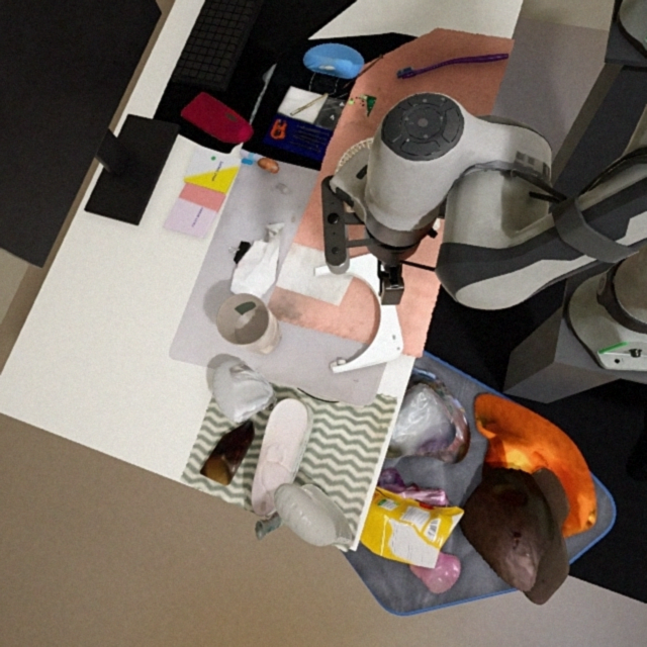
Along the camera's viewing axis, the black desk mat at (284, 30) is 1104 millimetres out.
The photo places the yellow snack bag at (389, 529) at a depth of 1064 millimetres.
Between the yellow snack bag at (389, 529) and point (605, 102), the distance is 1062 millimetres.
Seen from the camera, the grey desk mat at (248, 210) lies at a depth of 1008 millimetres.
